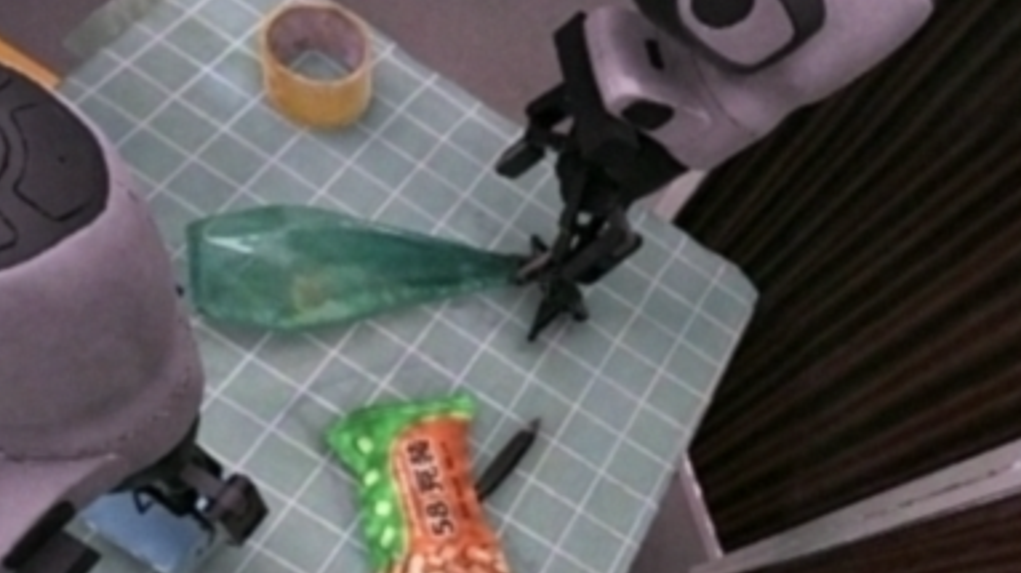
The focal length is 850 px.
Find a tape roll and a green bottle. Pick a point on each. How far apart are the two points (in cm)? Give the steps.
Tape roll: at (278, 33), depth ≈ 73.2 cm
Green bottle: at (281, 249), depth ≈ 59.9 cm
Gap across the image ≈ 21.5 cm
Depth gap = 73.2 - 59.9 = 13.3 cm
Straight-line distance = sqrt(gap across the image^2 + depth gap^2) = sqrt(21.5^2 + 13.3^2) = 25.3 cm
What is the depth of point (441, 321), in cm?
72.7
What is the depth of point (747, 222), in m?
1.157
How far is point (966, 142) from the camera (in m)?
0.803
